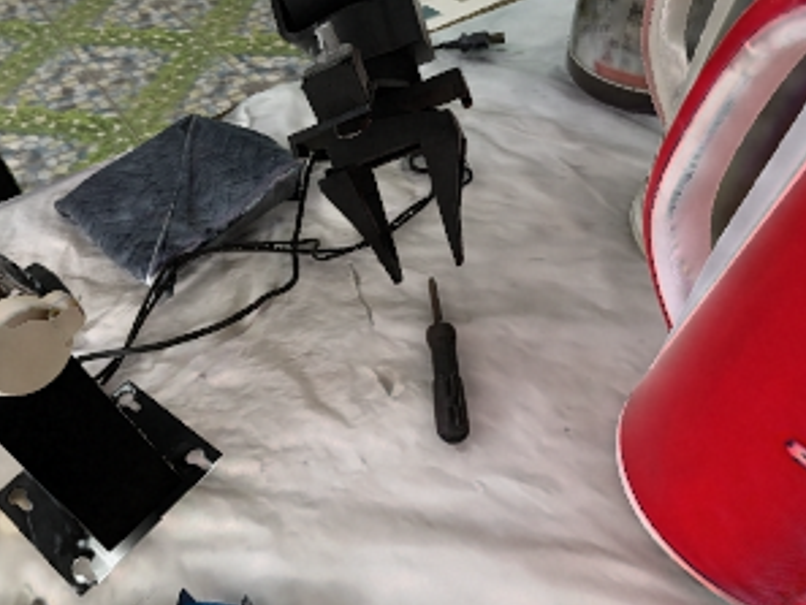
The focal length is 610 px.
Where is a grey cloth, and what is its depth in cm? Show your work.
Pixel: (175, 204)
Edge pixels: (95, 244), (273, 138)
Span in the image = sqrt((273 - 95)^2 + (244 - 138)^2) = 207 px
Physical span ≈ 17.0 cm
Distance = focal length * physical span / span in the image = 610 * 17.0 / 207 = 50.1 cm
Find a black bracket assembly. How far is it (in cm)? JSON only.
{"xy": [85, 495], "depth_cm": 31.3}
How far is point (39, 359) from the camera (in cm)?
21.3
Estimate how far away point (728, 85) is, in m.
0.258
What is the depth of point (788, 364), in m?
0.224
